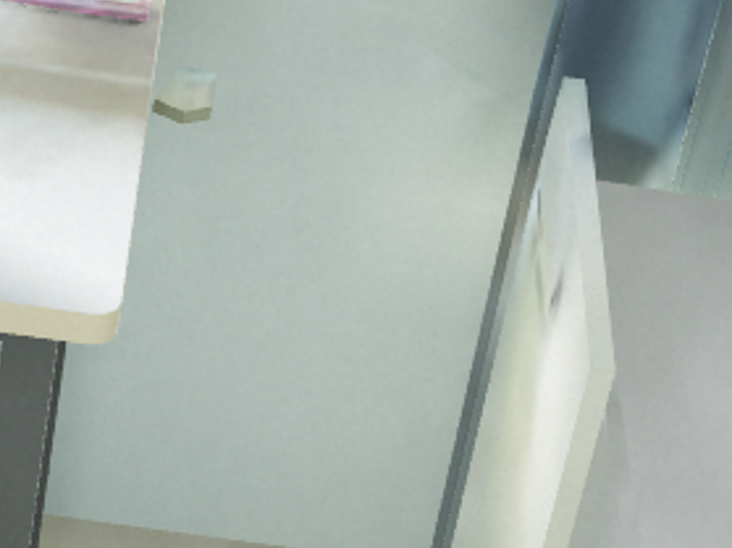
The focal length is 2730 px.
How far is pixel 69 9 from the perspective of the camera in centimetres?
229.5

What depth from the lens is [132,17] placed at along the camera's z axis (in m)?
2.303

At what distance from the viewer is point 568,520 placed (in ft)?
7.219

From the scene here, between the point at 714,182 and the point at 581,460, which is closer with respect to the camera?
the point at 581,460

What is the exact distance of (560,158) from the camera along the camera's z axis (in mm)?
2400

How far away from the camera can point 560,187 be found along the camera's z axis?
2.378 m

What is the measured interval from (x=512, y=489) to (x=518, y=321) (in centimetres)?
18.1

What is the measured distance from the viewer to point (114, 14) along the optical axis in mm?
2301

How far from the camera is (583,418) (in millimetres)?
2146

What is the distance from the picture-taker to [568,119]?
2.392 metres

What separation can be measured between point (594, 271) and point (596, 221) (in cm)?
7.0

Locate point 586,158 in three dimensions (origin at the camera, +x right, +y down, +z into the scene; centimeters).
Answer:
(19.0, -9.9, 234.8)

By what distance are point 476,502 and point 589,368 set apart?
0.515 metres

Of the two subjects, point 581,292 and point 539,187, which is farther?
point 539,187

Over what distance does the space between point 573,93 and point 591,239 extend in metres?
0.218

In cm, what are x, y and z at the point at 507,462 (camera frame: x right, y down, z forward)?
(12.7, 17.0, 244.9)

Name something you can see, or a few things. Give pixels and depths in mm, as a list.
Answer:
- white board (568, 289): 2267 mm

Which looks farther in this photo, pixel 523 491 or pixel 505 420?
pixel 505 420
